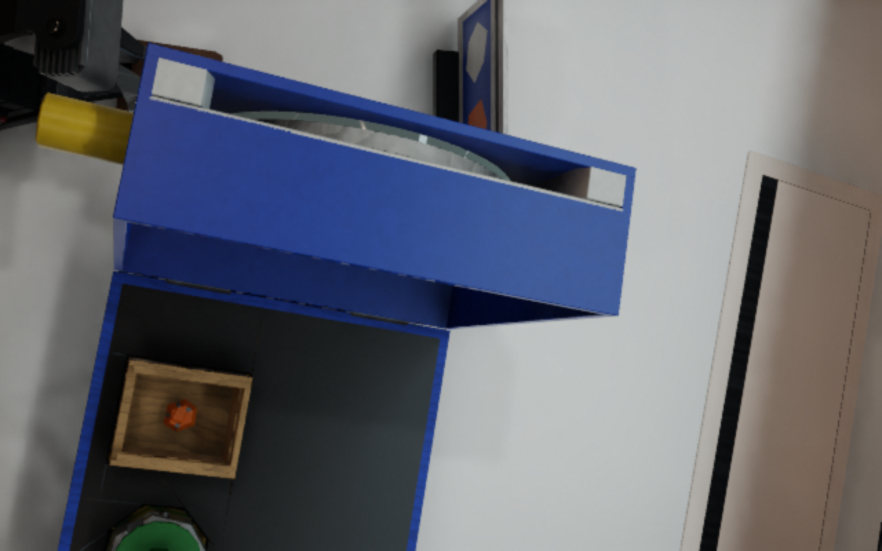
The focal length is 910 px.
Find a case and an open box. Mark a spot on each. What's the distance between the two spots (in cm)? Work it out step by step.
Case: at (360, 484), depth ≈ 45.2 cm
Open box: at (137, 404), depth ≈ 42.5 cm
Offset across the image ≈ 11.1 cm
Depth offset = 45.2 - 42.5 = 2.7 cm
Straight-line distance = √(offset across the image² + depth offset²) = √(11.1² + 2.7²) = 11.4 cm
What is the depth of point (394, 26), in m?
0.52
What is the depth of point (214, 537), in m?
0.43
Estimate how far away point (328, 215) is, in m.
0.28
